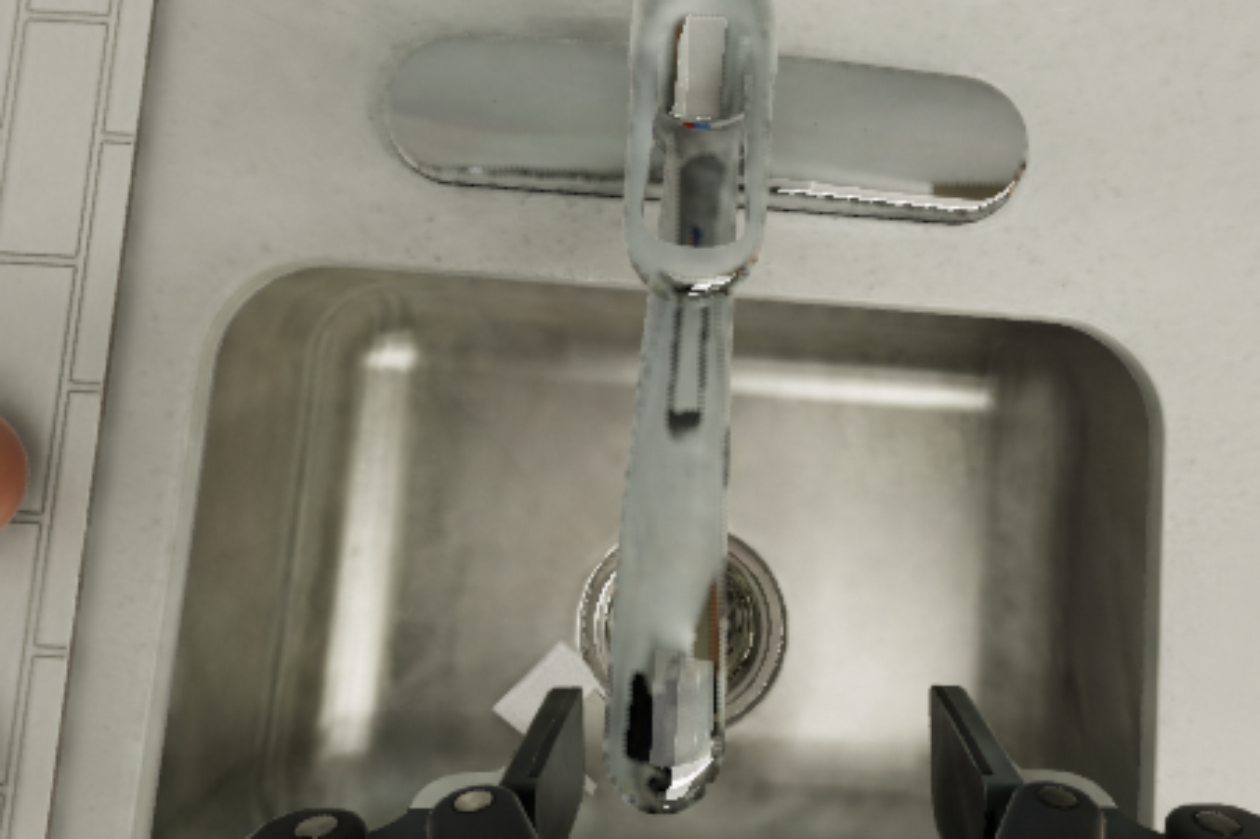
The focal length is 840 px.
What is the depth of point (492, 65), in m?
0.326
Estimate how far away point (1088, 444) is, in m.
0.419
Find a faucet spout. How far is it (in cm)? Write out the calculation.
Pixel: (653, 656)
Opposite edges: (616, 552), (727, 554)
Size in pixels = √((727 - 616)² + (554 - 552)²) = 111 px
Physical size ≈ 2.4 cm
Depth = focal length × physical size / size in pixels = 840 × 2.4 / 111 = 18.2 cm
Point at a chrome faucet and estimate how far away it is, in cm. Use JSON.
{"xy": [701, 12], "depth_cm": 23.3}
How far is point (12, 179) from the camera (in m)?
0.329
